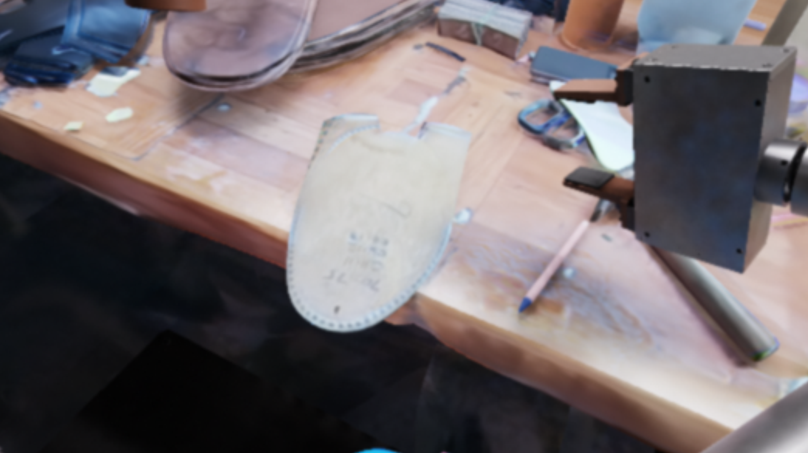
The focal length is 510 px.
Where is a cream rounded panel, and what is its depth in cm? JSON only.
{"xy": [406, 201], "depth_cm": 51.6}
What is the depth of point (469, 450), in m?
0.826
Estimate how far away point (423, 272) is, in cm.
45.9
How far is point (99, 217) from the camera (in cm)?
106.8
